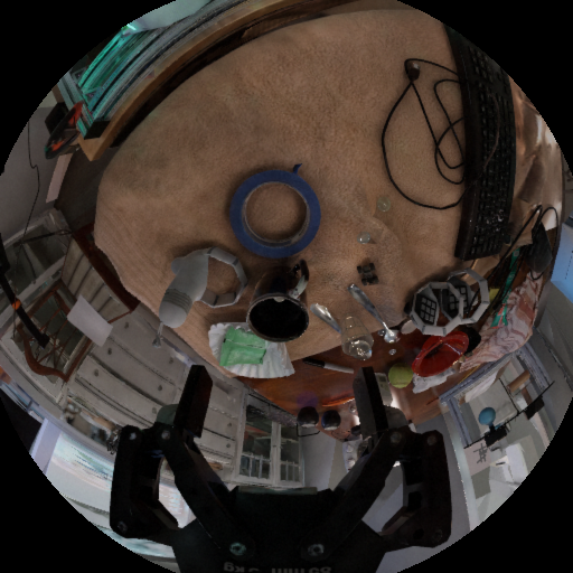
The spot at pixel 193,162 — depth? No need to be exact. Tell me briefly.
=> About 21 centimeters.
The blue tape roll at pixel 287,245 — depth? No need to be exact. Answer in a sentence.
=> I'd estimate 25 centimeters.
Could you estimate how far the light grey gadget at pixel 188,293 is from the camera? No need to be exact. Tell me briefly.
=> 22 centimeters.
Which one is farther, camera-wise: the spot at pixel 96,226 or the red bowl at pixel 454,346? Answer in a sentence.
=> My answer is the red bowl at pixel 454,346.
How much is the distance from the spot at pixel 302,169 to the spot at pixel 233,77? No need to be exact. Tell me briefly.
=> Just about 15 centimeters.
